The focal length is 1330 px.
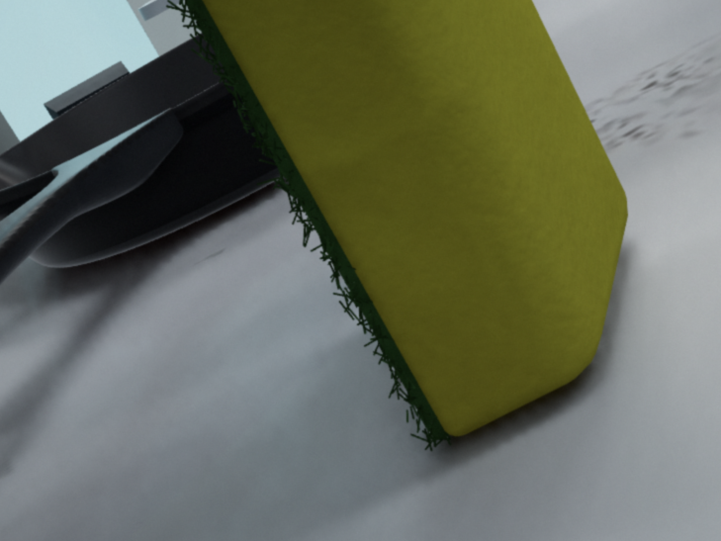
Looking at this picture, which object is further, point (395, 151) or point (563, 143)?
point (563, 143)

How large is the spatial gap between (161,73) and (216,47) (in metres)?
0.430

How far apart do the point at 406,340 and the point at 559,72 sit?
0.055 meters

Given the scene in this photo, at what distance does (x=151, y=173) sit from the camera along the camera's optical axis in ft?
1.290

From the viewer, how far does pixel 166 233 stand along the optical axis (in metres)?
0.420

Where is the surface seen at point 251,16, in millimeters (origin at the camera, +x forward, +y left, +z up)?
(166, 14, 32)

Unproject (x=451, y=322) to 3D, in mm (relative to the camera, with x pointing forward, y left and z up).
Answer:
(178, -12, -7)

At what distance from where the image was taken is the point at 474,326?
0.581 ft

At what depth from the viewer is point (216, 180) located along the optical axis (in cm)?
40.3

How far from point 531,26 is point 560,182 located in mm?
30

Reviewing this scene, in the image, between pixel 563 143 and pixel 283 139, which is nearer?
pixel 283 139

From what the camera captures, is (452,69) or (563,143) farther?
(563,143)

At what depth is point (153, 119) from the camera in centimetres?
38.5

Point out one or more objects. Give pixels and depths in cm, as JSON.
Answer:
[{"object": "yellow green sponge", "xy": [393, 170], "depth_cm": 17.1}]

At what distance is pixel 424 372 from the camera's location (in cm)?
18.2

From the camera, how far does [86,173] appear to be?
0.361 metres

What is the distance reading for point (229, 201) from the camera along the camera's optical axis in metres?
0.410
